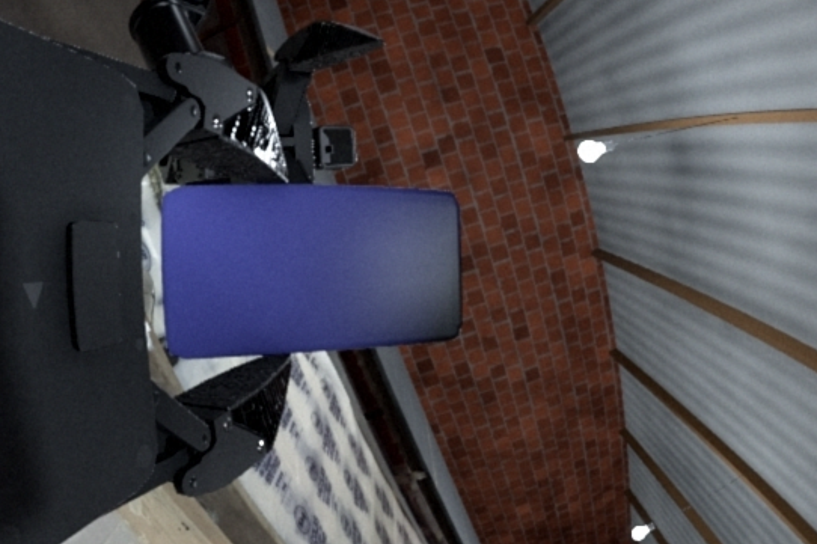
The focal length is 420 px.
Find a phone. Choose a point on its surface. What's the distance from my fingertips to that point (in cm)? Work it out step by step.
Where the fingertips would meet: pixel (288, 268), depth ~ 19.6 cm
Phone: pixel (258, 240), depth ~ 17.2 cm
Forward = object depth - fingertip depth = 17.2 - 19.6 = -2.4 cm
Right of the fingertips ~ -0.6 cm
Down from the fingertips ~ -1.1 cm
Total distance = sqrt(forward**2 + right**2 + down**2) = sqrt((-2.4)**2 + (-0.6)**2 + (-1.1)**2) = 2.7 cm
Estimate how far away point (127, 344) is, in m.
0.063
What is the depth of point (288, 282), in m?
0.180
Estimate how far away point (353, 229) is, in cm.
19.4
